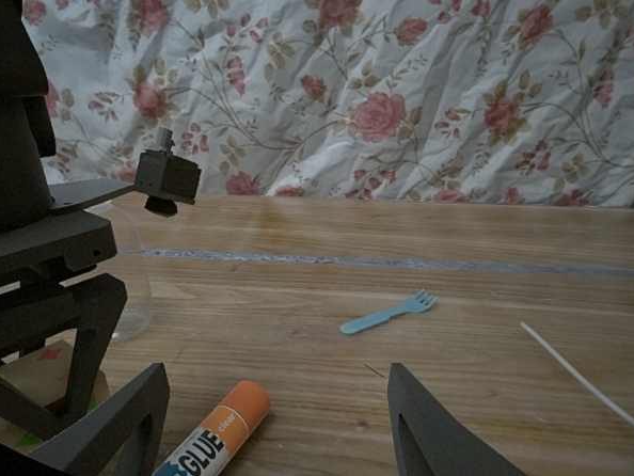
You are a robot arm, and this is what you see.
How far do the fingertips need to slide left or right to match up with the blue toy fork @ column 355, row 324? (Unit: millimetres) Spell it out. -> right: fifty-six millimetres
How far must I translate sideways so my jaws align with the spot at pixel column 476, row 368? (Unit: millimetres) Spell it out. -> right: one hundred forty-four millimetres
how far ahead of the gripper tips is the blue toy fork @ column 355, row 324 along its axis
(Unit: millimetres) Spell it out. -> one hundred eighty-six millimetres
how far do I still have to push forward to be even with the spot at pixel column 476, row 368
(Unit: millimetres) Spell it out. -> one hundred thirty-two millimetres
